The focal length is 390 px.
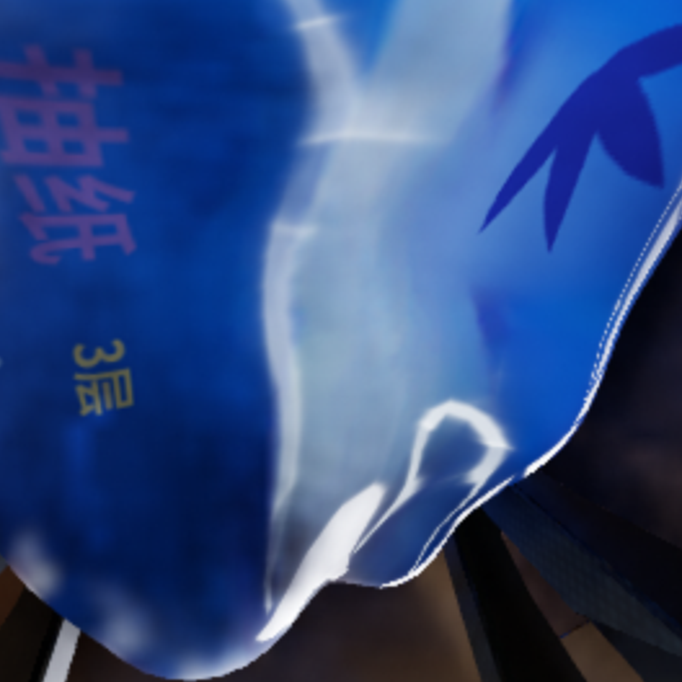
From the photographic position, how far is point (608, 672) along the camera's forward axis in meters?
0.09

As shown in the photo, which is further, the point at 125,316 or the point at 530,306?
the point at 530,306

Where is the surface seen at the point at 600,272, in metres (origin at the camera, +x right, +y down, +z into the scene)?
(0.031, -0.010, 0.054)

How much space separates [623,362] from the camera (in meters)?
0.08

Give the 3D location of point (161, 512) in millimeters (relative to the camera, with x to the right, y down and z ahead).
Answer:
(-22, 19, 45)

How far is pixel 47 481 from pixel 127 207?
0.03 meters

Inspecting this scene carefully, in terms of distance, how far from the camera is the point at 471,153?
0.04m

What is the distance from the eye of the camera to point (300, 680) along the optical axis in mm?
105

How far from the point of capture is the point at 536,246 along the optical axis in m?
0.05

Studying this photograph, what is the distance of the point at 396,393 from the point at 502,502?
34 millimetres

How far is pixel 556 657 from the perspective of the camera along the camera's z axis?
82 mm

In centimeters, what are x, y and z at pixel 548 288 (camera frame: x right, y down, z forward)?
(2.5, -0.8, 5.4)

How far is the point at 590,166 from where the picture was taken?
1.60 inches

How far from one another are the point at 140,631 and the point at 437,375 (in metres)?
0.05

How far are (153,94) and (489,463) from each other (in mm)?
65

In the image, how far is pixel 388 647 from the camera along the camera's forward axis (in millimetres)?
115

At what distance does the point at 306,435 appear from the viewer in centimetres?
4.9

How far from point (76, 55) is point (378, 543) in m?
0.08

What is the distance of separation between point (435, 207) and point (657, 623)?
1.88 inches
